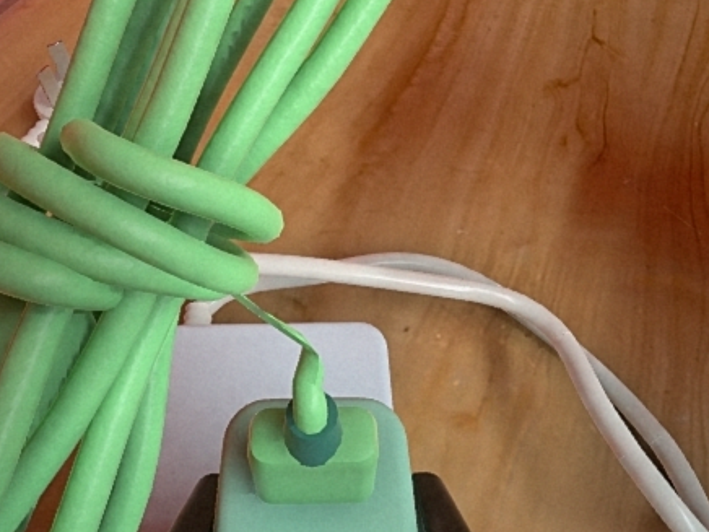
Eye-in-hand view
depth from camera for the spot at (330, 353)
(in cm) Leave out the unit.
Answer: 18.4
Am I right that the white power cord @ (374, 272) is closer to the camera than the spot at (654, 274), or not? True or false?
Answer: true
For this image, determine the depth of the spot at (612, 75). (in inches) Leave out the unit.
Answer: 11.6
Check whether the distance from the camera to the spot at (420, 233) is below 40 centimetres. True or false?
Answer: true
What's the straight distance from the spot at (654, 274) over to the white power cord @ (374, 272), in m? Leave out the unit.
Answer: 0.110
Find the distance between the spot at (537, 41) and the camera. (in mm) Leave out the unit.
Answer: 307
